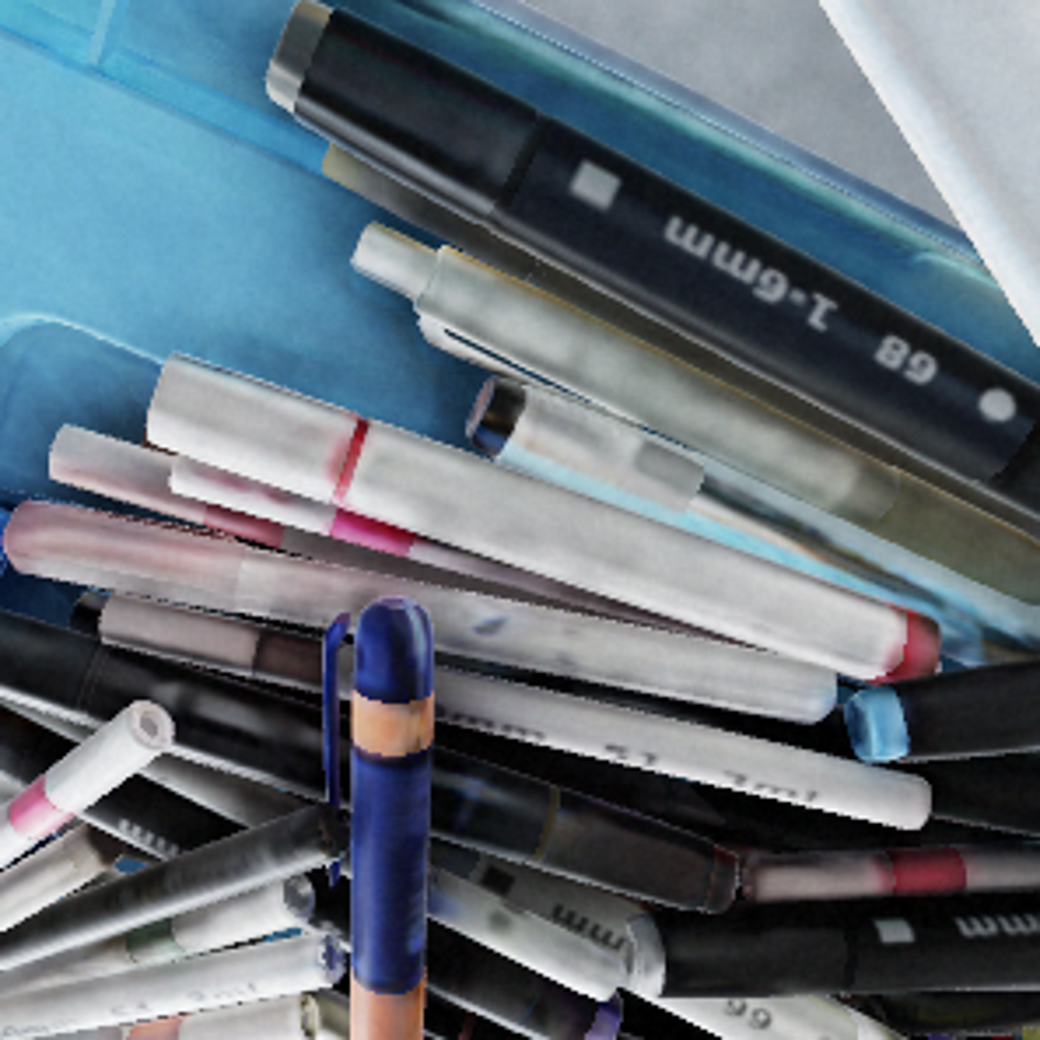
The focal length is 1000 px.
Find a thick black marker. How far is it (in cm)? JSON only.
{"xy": [407, 106], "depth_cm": 13.2}
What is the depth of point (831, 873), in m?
0.18
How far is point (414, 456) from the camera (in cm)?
14.9
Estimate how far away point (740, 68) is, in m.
0.15
